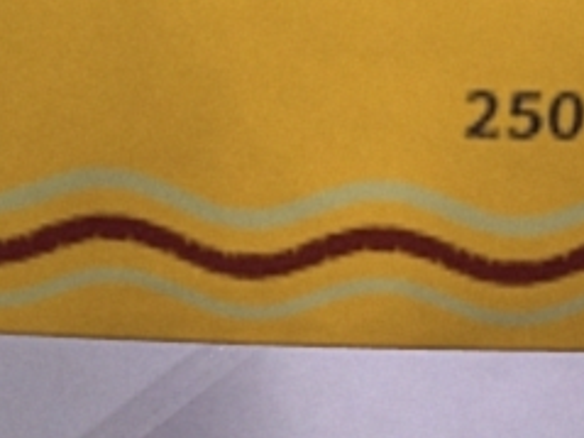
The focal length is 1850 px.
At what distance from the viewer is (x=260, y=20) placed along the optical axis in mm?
127

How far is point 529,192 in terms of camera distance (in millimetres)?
132

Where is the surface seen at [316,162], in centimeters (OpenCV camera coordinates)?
(0.2, -0.4, 13.2)

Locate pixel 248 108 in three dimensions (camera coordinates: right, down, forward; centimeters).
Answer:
(-0.3, -0.8, 13.0)

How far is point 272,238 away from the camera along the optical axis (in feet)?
0.444

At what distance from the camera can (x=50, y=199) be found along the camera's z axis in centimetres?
13.6

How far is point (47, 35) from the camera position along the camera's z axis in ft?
0.425

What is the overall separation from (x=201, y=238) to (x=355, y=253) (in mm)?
11

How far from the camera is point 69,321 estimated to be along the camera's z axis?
0.461 ft

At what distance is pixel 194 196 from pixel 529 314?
0.086 feet

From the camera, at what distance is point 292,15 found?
0.416 ft

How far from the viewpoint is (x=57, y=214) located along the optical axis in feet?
0.447

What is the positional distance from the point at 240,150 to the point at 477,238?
18 mm

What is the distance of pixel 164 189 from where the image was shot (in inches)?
5.28

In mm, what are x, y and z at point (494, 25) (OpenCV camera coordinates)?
(14, -13, 126)
